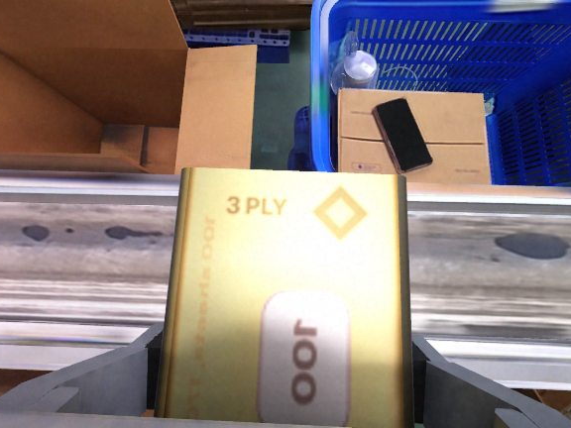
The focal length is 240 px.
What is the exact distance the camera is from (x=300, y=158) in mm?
821

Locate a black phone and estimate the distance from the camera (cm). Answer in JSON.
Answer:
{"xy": [399, 113], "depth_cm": 53.3}

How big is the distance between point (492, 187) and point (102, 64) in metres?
0.66

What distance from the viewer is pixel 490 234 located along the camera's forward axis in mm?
277

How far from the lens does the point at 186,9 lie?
1.05 m

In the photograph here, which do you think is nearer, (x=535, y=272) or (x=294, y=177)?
(x=294, y=177)

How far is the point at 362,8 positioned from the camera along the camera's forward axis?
528 millimetres

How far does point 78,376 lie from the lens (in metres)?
0.06

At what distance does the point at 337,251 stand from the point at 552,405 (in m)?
1.36

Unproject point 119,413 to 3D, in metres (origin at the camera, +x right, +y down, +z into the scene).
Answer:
(-0.042, 0.051, 0.063)

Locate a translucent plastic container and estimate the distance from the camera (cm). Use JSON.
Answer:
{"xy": [354, 75], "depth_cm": 55.6}

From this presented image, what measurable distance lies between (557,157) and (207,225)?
0.94 metres

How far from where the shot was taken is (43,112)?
1.709 feet

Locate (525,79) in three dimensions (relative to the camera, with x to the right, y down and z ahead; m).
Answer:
(0.691, -0.386, 0.684)

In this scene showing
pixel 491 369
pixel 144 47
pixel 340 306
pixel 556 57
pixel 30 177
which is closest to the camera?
pixel 340 306

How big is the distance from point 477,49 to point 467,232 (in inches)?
24.24

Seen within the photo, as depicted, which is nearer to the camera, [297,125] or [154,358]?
[154,358]

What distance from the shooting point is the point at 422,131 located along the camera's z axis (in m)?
0.54

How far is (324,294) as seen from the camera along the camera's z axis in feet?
0.22
